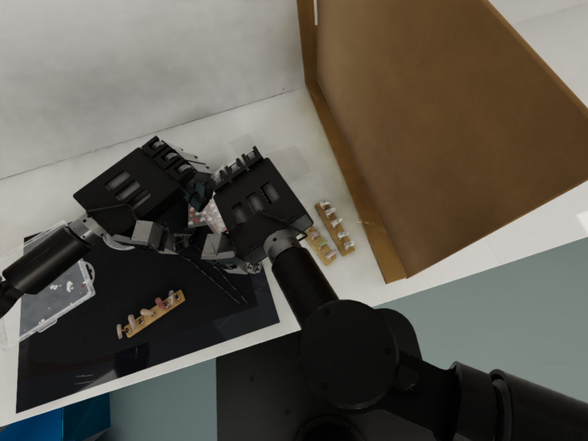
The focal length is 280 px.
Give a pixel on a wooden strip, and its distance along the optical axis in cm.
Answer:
(337, 235), 51.8 cm

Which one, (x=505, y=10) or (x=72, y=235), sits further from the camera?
(x=505, y=10)

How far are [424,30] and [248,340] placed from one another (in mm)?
475

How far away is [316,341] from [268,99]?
60.2 centimetres

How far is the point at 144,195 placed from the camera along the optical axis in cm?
44.1

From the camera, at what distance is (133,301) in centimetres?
50.9

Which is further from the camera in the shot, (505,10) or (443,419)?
(505,10)

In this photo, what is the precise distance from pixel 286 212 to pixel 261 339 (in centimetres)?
24.7

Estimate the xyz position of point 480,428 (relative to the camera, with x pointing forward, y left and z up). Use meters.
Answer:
(0.169, -0.114, -0.126)

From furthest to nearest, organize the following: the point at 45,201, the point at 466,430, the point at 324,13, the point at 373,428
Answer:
the point at 373,428
the point at 45,201
the point at 324,13
the point at 466,430

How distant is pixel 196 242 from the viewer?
54.1cm

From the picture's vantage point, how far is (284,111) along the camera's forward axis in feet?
2.10

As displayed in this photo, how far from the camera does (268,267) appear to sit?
512 mm

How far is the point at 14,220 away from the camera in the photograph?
1.946 ft

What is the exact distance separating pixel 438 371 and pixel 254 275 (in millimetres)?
352

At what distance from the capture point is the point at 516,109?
188mm

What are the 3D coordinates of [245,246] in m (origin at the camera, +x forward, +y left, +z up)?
(0.346, 0.060, -0.032)

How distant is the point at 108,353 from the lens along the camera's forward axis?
18.89 inches
